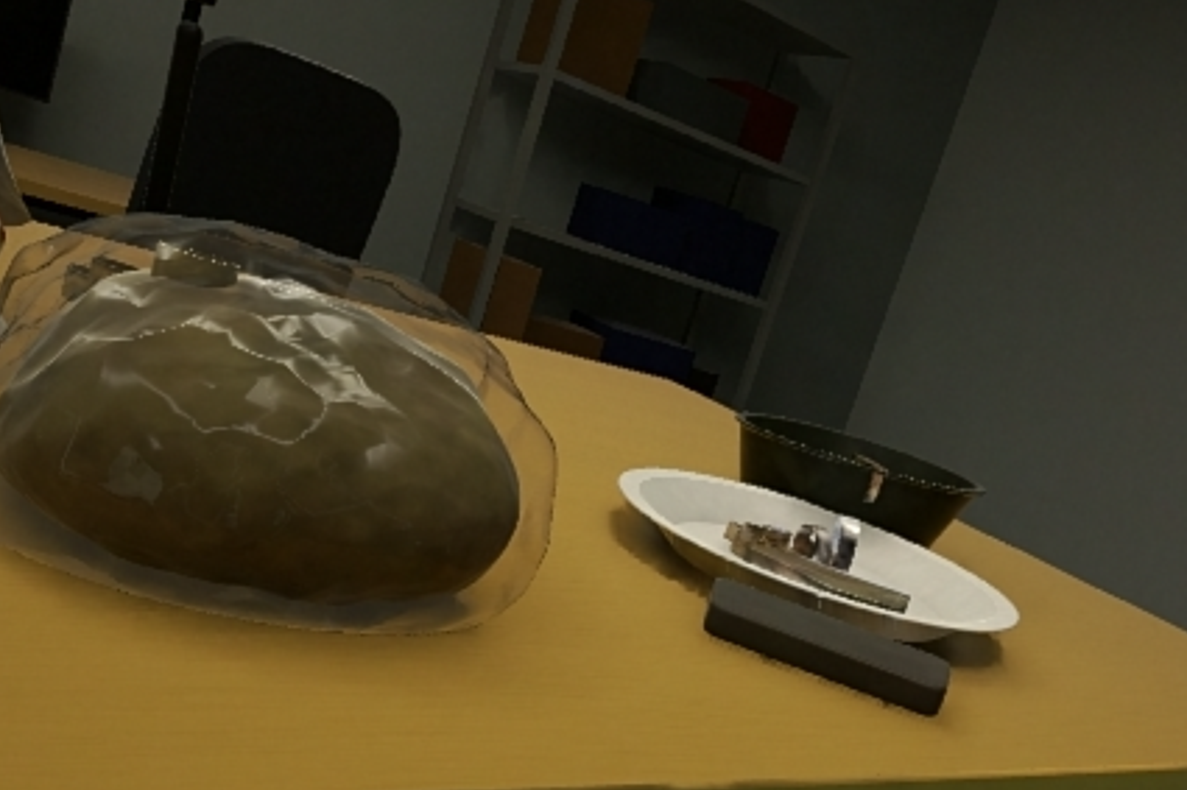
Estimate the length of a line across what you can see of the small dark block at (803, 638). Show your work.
True size: about 10.6 cm
Edge pixels: (706, 602), (946, 692)
Apparent size = sqrt((946 - 706)^2 + (692 - 602)^2) = 256 px
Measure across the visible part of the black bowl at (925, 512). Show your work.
True size: about 15.4 cm
Edge pixels: (740, 437), (957, 515)
Apparent size = sqrt((957 - 740)^2 + (515 - 437)^2) = 231 px
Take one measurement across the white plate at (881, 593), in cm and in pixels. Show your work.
True size: about 21.4 cm
Edge pixels: (620, 490), (1012, 627)
Apparent size = sqrt((1012 - 620)^2 + (627 - 490)^2) = 415 px
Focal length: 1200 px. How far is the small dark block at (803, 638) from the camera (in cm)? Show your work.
Depth = focal length * true size / apparent size = 1200 * 10.6 / 256 = 49.7 cm
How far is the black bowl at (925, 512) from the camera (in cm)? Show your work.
Depth = focal length * true size / apparent size = 1200 * 15.4 / 231 = 80.0 cm
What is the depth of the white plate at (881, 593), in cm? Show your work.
Depth = focal length * true size / apparent size = 1200 * 21.4 / 415 = 61.9 cm
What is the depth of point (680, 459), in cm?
92.1
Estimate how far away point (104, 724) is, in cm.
28.4
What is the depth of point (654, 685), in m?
0.43
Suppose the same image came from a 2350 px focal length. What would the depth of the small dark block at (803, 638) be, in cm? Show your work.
Depth = focal length * true size / apparent size = 2350 * 10.6 / 256 = 97.3 cm
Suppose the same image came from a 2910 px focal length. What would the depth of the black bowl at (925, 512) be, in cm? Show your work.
Depth = focal length * true size / apparent size = 2910 * 15.4 / 231 = 194.0 cm
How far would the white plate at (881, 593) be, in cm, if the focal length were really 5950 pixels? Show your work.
Depth = focal length * true size / apparent size = 5950 * 21.4 / 415 = 306.8 cm
